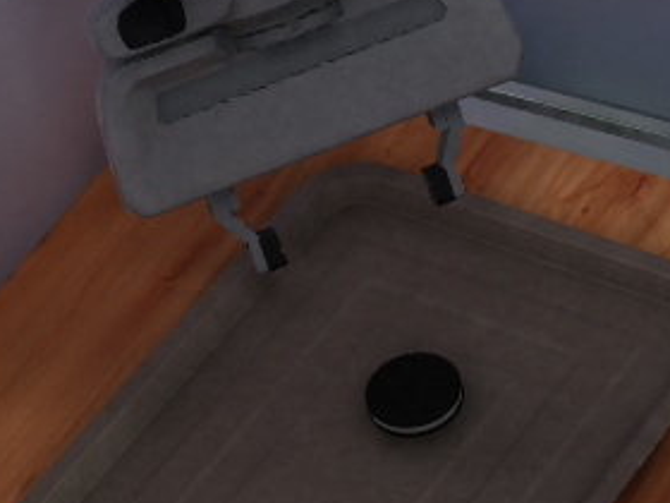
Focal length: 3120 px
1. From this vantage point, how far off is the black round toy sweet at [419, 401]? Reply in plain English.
It's 4.9 ft away.
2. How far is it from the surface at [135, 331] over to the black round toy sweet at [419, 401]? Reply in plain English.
approx 0.6 ft
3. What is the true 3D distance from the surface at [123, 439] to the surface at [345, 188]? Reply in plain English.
Looks like 0.6 ft.
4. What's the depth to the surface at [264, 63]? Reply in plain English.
Estimated at 4.7 ft.
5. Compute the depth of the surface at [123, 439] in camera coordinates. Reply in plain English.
Roughly 5.0 ft.
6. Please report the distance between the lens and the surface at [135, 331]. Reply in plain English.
Somewhere near 5.2 ft.
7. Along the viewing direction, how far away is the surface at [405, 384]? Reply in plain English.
I'd estimate 4.9 ft.
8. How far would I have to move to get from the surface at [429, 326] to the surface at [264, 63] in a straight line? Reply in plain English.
Best guess: 0.6 ft.
